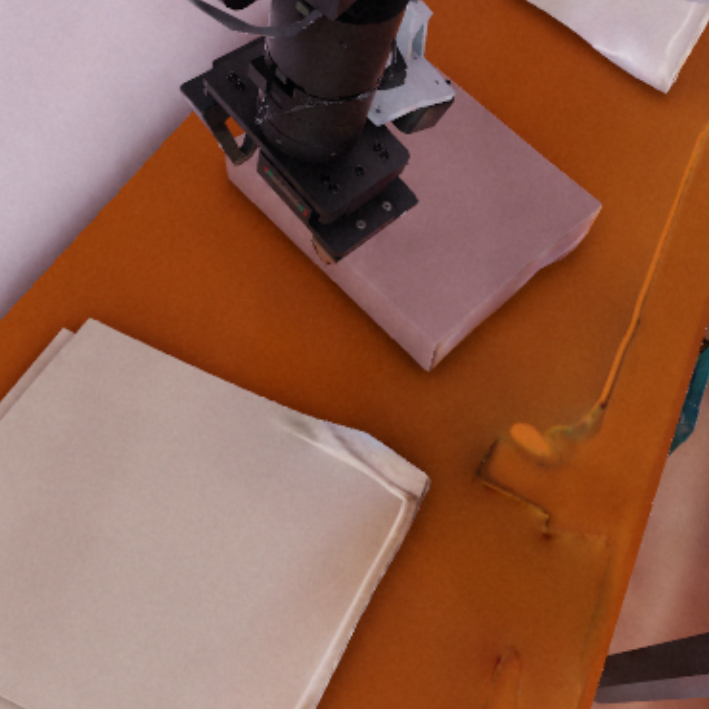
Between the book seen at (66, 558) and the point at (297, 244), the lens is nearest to the book seen at (66, 558).
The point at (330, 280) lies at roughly 59.4 centimetres from the camera.
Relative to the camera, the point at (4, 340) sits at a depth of 55.8 centimetres.
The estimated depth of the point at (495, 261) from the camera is 55.2 centimetres.
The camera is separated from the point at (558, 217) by 57.5 centimetres.
